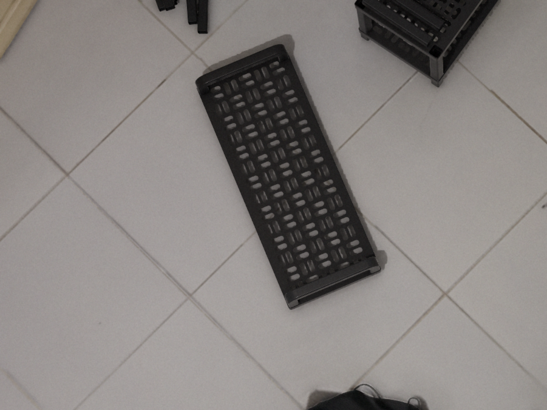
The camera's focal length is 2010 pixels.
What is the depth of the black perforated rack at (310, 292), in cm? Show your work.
Actual span ≈ 56.2 cm
Opposite edges: (238, 60), (335, 291)
Span in pixels = √((335 − 238)² + (291 − 60)²) = 251 px
Distance from the camera = focal length × actual span ÷ span in pixels = 2010 × 56.2 ÷ 251 = 450.0 cm
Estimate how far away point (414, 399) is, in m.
4.37
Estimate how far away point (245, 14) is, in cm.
458.1
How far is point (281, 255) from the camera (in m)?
4.46
